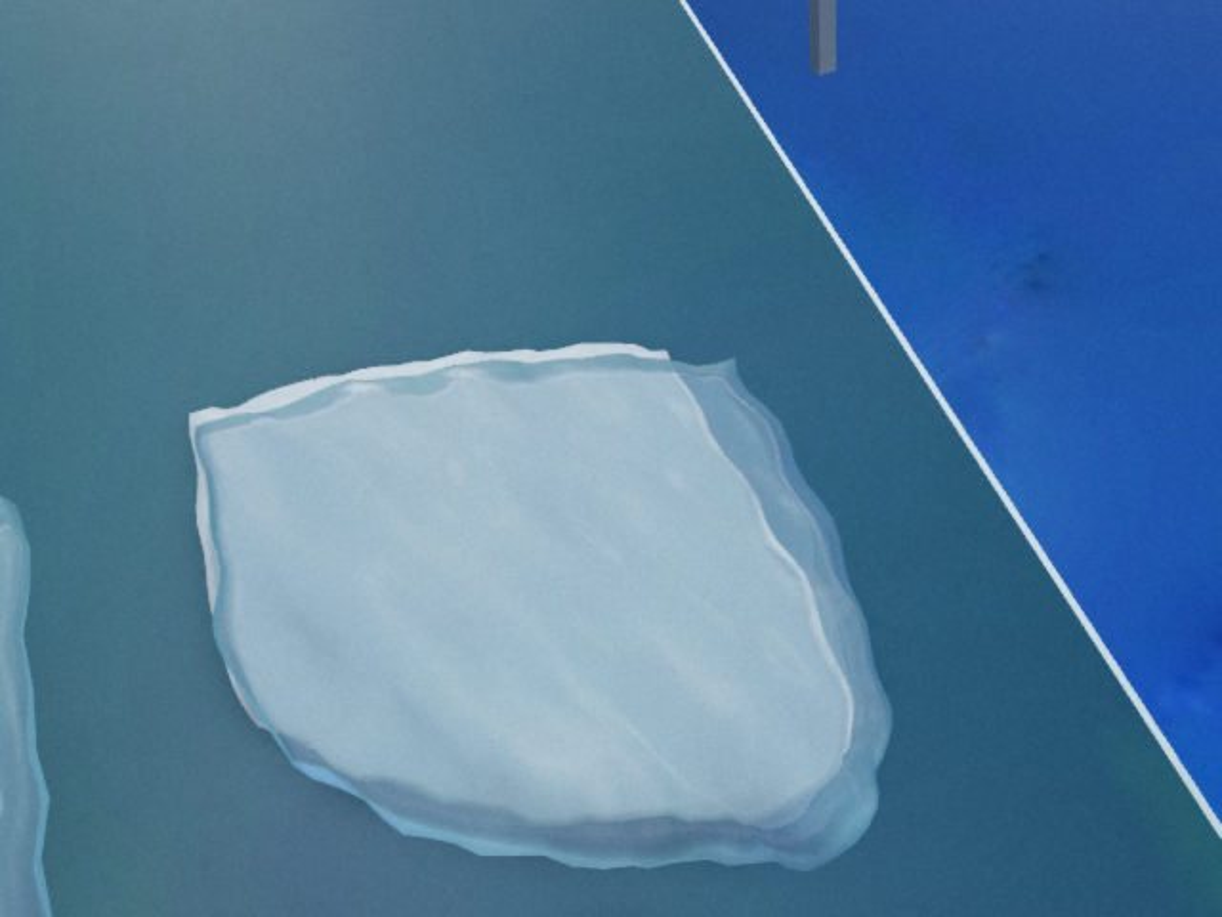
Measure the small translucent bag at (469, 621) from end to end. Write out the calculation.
Physical size ≈ 16.4 cm
Endpoints: (216, 639), (855, 596)
Size in pixels = √((855 − 216)² + (639 − 596)²) = 640 px
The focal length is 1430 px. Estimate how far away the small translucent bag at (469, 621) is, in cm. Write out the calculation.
Depth = focal length × physical size ÷ size in pixels = 1430 × 16.4 ÷ 640 = 36.6 cm
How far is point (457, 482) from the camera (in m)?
0.39
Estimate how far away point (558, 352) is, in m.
0.45
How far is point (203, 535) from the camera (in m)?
0.40
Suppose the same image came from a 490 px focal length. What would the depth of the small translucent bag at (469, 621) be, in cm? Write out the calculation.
Depth = focal length × physical size ÷ size in pixels = 490 × 16.4 ÷ 640 = 12.6 cm
